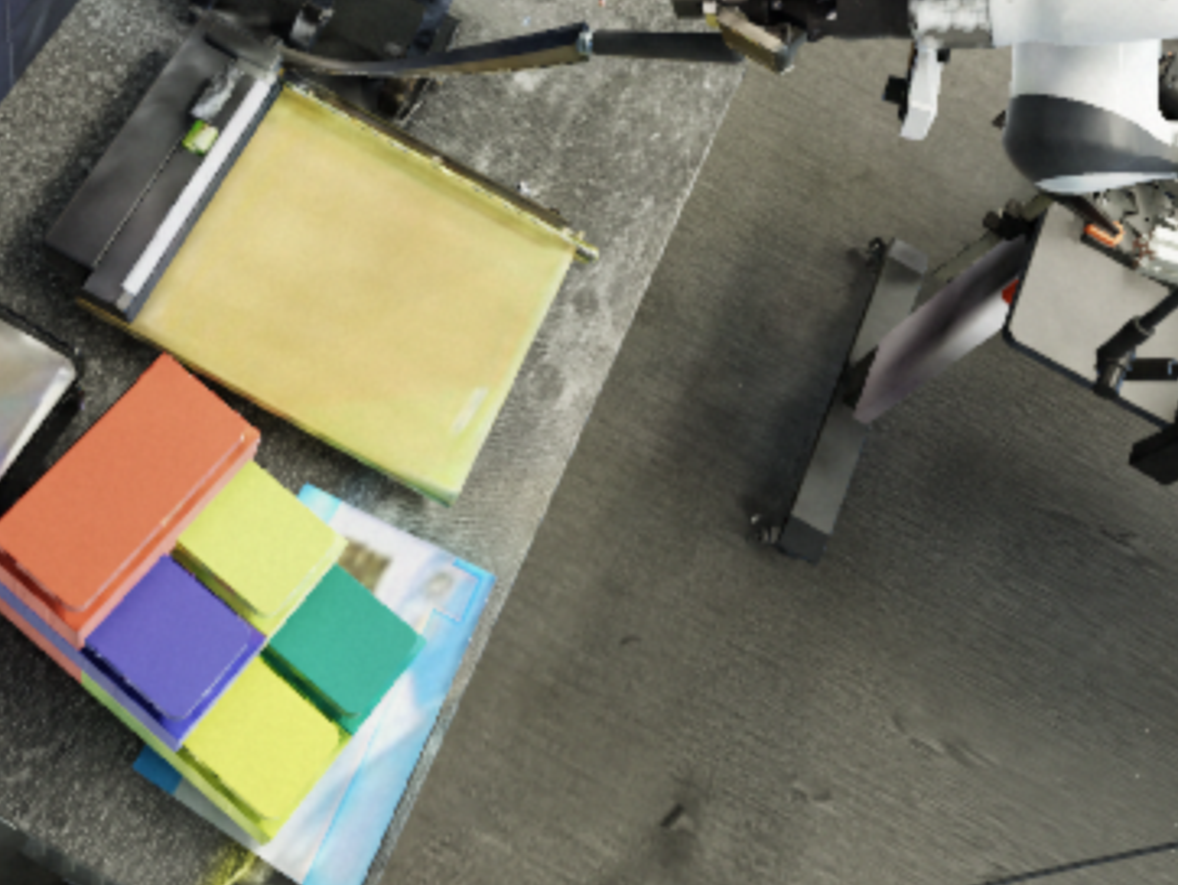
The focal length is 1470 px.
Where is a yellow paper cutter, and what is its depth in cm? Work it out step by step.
Location: (343, 209)
Endpoints: (189, 31), (563, 276)
Span in the image = √((563 − 189)² + (276 − 31)²) = 447 px
True span ≈ 41.9 cm
Depth = focal length × true span / span in the image = 1470 × 41.9 / 447 = 137.8 cm
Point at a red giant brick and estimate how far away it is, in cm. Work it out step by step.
Location: (141, 450)
Endpoints: (23, 600), (211, 393)
Span in the image = √((211 − 23)² + (600 − 393)²) = 280 px
True span ≈ 19.5 cm
Depth = focal length × true span / span in the image = 1470 × 19.5 / 280 = 102.4 cm
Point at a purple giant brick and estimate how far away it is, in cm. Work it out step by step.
Location: (144, 655)
Endpoints: (76, 666), (173, 556)
Span in the image = √((173 − 76)² + (666 − 556)²) = 147 px
True span ≈ 11.4 cm
Depth = focal length × true span / span in the image = 1470 × 11.4 / 147 = 114.0 cm
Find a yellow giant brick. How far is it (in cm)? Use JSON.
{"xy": [274, 727], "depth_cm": 111.5}
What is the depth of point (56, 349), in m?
1.170
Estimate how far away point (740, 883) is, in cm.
207.3
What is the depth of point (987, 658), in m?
2.290
